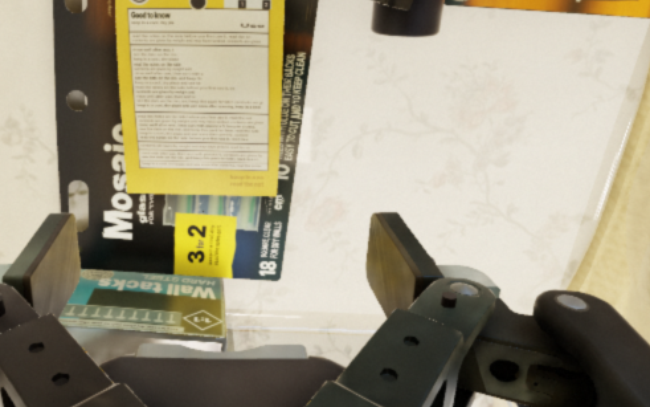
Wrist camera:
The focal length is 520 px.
camera-nearest of the flat yellow box near 183,21 and the point at 208,359 ... The point at 208,359
depth of the point at 138,378 ... 0.083m
range to the point at 603,337 ... 0.105m
